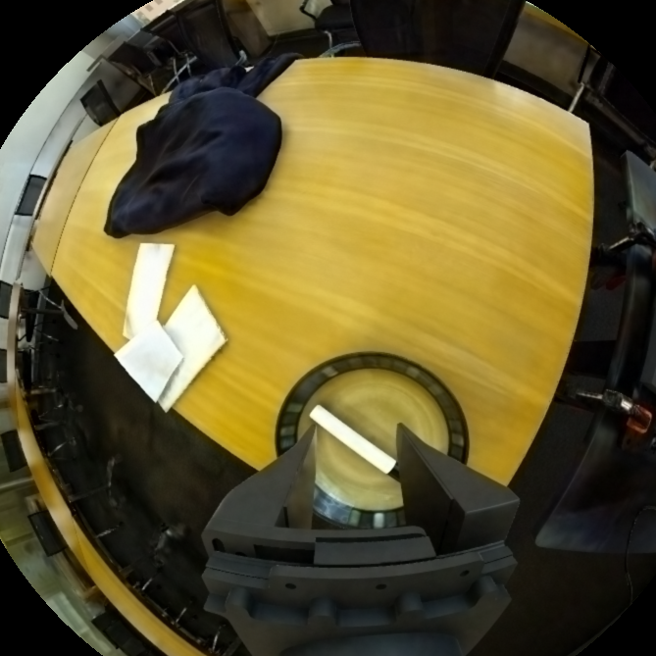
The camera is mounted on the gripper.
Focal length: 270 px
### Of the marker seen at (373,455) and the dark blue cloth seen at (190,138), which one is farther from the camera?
dark blue cloth

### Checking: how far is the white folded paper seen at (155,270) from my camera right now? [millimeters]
421

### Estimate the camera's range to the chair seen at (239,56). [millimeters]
627

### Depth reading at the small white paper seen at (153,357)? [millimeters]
382

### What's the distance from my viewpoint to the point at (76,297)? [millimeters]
564

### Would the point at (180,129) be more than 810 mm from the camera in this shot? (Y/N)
N

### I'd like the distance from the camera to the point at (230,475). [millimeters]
1197

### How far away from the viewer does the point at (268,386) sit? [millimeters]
343

